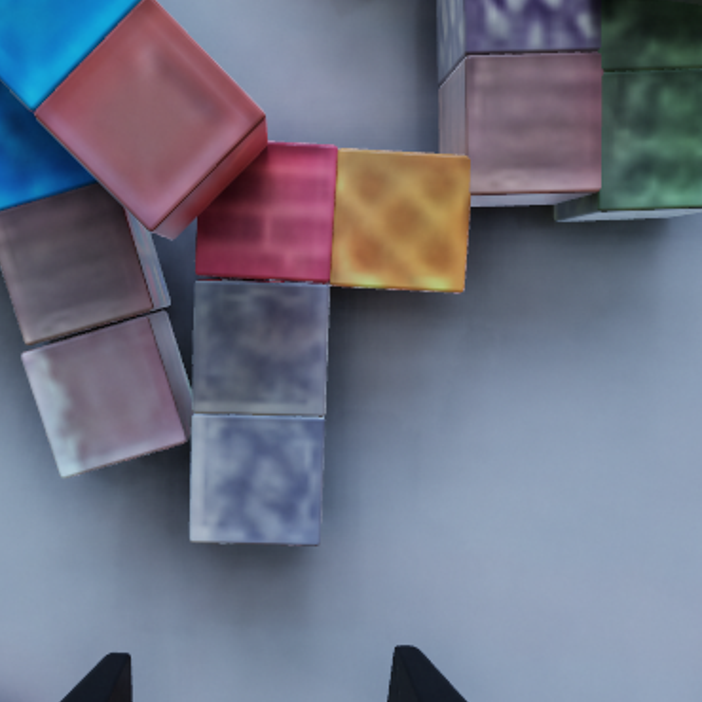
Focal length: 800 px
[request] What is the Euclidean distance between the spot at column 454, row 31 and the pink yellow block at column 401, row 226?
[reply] 0.032 metres
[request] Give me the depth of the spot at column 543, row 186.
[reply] Its depth is about 0.119 metres.
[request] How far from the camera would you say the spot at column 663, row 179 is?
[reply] Roughly 0.121 metres.
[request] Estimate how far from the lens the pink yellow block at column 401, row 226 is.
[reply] Maybe 0.118 metres.
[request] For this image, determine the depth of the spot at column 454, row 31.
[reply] 0.123 metres or so.
